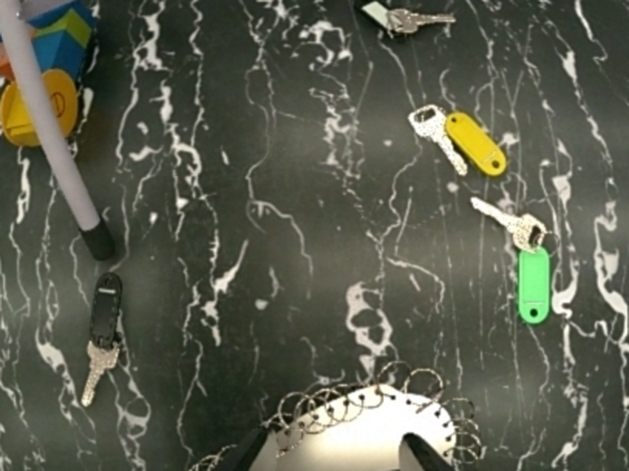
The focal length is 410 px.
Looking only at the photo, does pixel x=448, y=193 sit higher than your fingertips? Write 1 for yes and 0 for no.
1
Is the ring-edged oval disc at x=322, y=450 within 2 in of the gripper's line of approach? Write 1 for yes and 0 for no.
0
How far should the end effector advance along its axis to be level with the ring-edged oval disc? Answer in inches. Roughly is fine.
2
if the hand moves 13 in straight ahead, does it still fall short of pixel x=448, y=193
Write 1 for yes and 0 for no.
0
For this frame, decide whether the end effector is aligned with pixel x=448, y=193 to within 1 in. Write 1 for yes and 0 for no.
0
